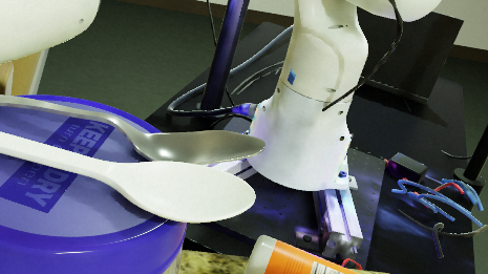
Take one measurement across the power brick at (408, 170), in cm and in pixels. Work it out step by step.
Real size ≈ 6.8 cm
Edge pixels: (389, 160), (423, 178)
Size in pixels = √((423 - 389)² + (178 - 160)²) = 38 px
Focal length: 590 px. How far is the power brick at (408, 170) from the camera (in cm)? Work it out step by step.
Distance from the camera = focal length × real size / size in pixels = 590 × 6.8 / 38 = 105.6 cm
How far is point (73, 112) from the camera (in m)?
0.259
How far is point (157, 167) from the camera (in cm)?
23.5
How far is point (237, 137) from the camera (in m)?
0.257
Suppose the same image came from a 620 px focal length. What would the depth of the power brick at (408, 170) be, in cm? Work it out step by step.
Distance from the camera = focal length × real size / size in pixels = 620 × 6.8 / 38 = 110.9 cm
